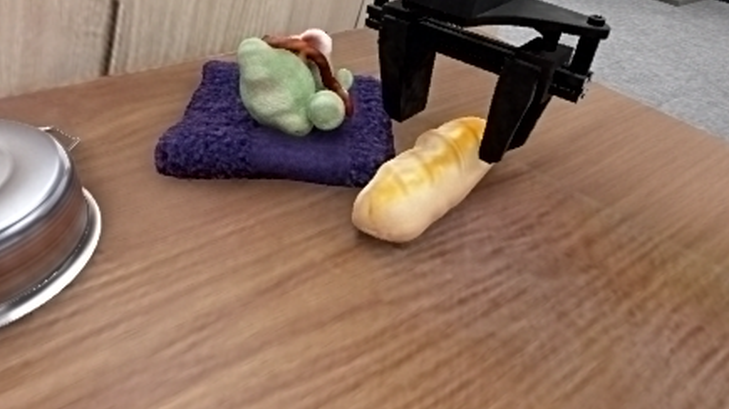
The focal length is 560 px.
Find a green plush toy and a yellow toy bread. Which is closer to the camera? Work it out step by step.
Green plush toy: at (270, 93), depth ≈ 25.2 cm
Yellow toy bread: at (431, 170), depth ≈ 22.8 cm
Depths: 22.8 < 25.2
Answer: yellow toy bread
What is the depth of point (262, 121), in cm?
26.5
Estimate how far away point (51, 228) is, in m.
0.19
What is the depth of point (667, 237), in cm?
24.8
